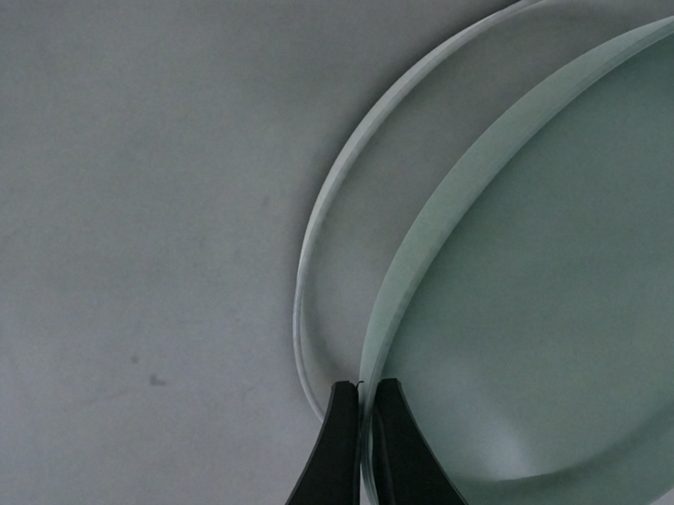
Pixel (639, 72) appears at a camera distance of 14 centimeters.
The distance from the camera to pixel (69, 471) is 20 centimeters.
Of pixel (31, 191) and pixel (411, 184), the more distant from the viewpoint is pixel (411, 184).
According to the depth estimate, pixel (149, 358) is 19 centimeters from the camera.
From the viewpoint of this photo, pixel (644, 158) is 16 centimeters away.
